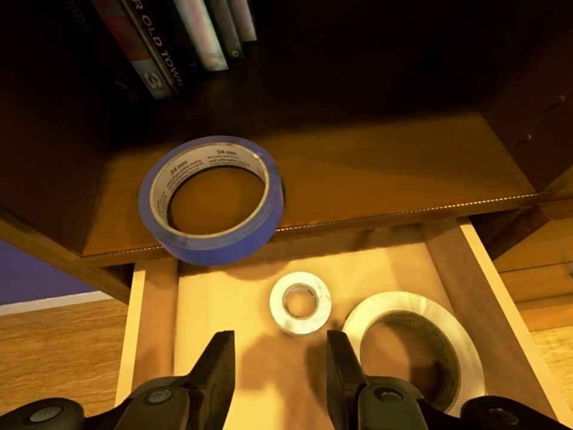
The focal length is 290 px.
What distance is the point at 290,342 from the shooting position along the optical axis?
28.1 cm

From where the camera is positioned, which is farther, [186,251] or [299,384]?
[299,384]

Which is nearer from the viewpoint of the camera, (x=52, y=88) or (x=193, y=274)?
(x=52, y=88)

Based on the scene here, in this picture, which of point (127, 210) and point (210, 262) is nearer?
point (210, 262)

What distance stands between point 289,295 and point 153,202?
171mm

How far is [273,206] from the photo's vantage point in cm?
18.5

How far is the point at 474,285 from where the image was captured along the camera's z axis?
251 mm

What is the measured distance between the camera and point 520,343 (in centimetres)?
20.8

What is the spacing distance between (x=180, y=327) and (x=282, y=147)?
0.204 m

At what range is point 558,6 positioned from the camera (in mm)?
181

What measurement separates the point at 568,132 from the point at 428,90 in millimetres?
123

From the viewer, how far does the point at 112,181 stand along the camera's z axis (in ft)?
0.774

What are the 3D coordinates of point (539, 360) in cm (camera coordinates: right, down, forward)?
(17.8, 10.2, 20.2)

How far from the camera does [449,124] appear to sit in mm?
253

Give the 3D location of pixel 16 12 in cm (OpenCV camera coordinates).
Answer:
(-15.9, -12.0, 17.7)

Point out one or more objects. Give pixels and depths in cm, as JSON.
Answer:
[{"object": "cabinet door", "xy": [525, 310], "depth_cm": 51.7}, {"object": "thin book", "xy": [138, 22], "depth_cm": 23.4}]

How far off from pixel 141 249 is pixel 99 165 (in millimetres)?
88

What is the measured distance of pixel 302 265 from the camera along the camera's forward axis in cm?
32.2
